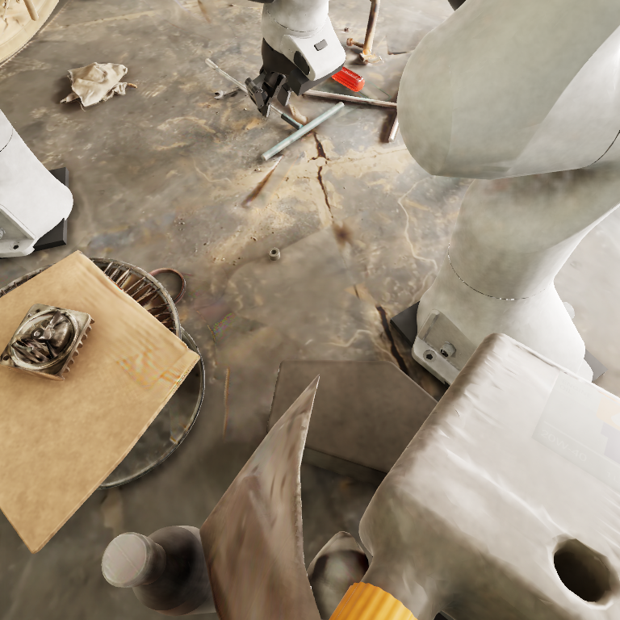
Operator: camera distance: the crumpled rag at pixel (x=95, y=86) less than the scrap panel at pixel (x=243, y=576)? (Y/N)
Robot: N
Operator: How much is the distance from the scrap panel at pixel (x=243, y=576) to the red screwdriver at pixel (x=345, y=75)?
Robot: approx. 857 millimeters
Operator: Is the red screwdriver at pixel (x=345, y=75) nearer than 400 millimeters to the camera or not? (Y/N)
Robot: N
Operator: Between the crumpled rag at pixel (x=95, y=86) and the spot at (x=416, y=155), how far is it?
Robot: approx. 830 millimeters
Operator: Is distance camera to the spot at (x=81, y=42) smaller than 1800 millimeters? (Y/N)
Robot: Y
Operator: Okay, the spot at (x=20, y=215) versus the spot at (x=291, y=383): which one's closer to the camera?
Robot: the spot at (x=291, y=383)
Operator: I need the actual distance from the spot at (x=20, y=215) to the spot at (x=260, y=510), not the on-screen one.
Robot: approx. 622 millimeters
Operator: For this image, determine the depth of the spot at (x=416, y=155).
Robot: approx. 338 millimeters
